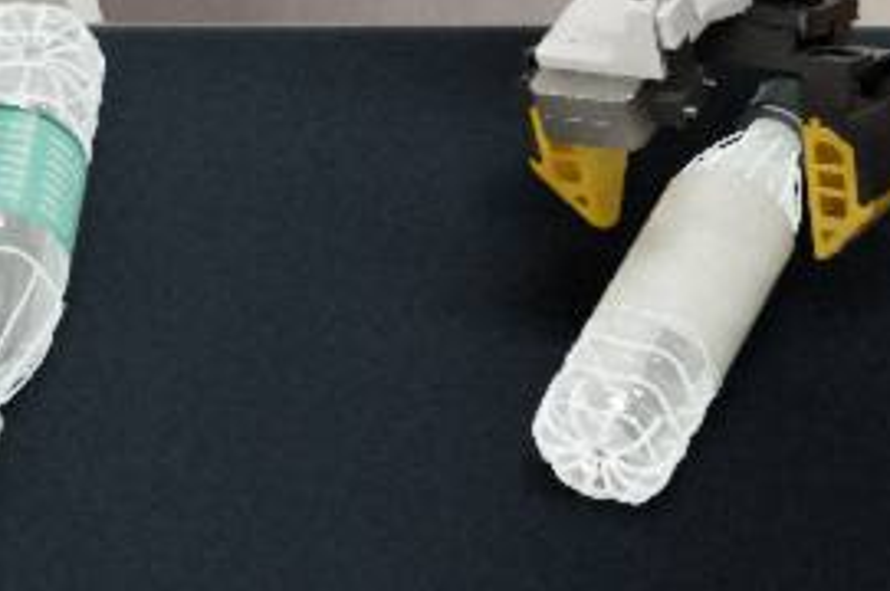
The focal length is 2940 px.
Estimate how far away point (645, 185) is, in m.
1.191
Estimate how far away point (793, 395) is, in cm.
111.3
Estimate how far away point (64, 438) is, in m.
1.118
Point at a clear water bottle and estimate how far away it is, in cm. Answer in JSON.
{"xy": [668, 284], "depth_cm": 108.4}
